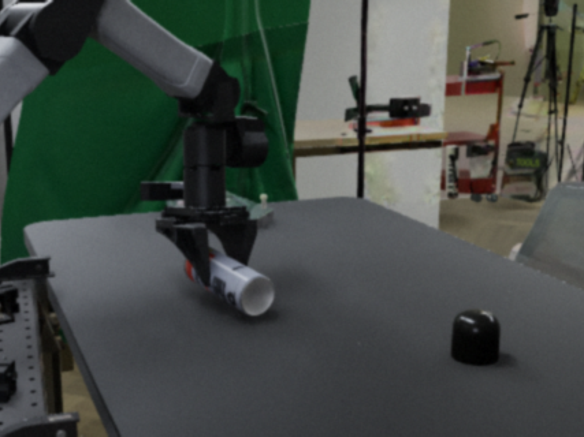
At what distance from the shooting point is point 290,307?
1093mm

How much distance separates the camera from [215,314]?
1.065m

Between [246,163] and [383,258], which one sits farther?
[383,258]

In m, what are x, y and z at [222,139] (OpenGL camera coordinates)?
(-0.092, 0.104, -1.108)

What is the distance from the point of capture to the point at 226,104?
42.72 inches

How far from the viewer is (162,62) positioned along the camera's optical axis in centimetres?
102.1

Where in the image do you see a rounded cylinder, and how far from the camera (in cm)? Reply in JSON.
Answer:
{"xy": [469, 336], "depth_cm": 91.3}

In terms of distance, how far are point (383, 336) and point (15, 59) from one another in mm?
519

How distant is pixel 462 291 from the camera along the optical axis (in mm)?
1165

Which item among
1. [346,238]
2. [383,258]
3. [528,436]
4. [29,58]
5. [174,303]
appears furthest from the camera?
[346,238]

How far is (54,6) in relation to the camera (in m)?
0.885

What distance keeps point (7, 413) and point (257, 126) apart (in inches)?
21.64

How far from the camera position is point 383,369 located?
2.970ft

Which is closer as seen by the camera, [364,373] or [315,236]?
[364,373]

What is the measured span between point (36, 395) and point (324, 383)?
28.8 centimetres

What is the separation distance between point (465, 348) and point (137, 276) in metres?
0.515

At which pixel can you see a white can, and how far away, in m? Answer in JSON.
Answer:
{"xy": [250, 284], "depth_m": 1.032}

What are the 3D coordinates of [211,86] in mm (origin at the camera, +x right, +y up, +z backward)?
(-103, 169, -1073)

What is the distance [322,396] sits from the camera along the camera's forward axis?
2.751ft
